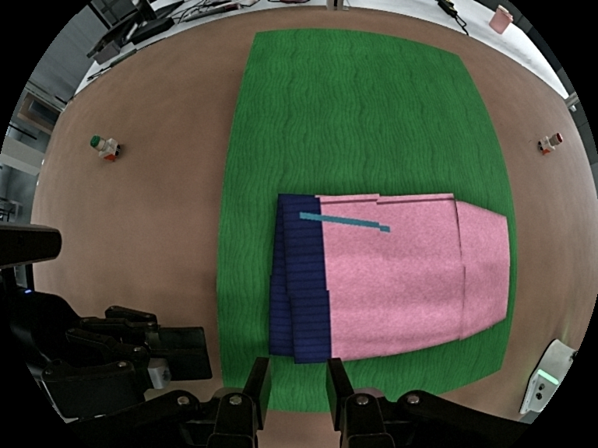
**Question:** From the camera's perspective on the wrist, up or down to point at the jogging trousers at pixel column 369, row 304?
**Answer:** up

**Question:** How far are the gripper fingertips from point column 311, row 148 (centimeters)?
**Answer:** 18.7

**Question:** Distance of point column 188, row 103 from the gripper fingertips (centimeters)?
**Answer:** 42.8

**Question:** TCP to point column 492, row 173, side/vertical/depth components (centimeters)?
**Answer:** right 24.5, then up 15.5, then forward 6.7

**Question:** How much reach is still needed along the approach axis to get level with the jogging trousers at pixel column 369, row 304 (centimeters)?
**Answer:** 6.0

**Question:** How far left/right must the TCP travel to sit in line with the jogging trousers at pixel column 369, row 304 (centimeters)?
**Answer:** right 5.7

